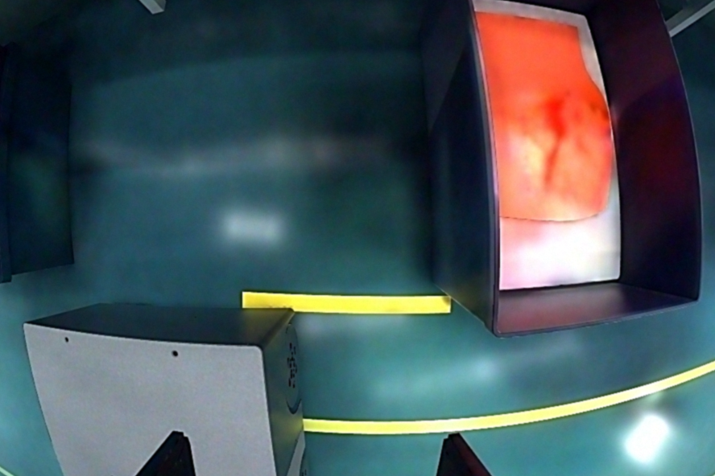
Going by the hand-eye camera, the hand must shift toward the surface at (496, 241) up.
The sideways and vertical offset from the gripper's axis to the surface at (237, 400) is 5.0 in to the left and 7.5 in down.
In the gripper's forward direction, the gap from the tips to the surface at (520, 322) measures 11.9 in.
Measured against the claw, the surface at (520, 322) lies right.
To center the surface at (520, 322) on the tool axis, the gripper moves 10.3 in to the right and 2.0 in down.
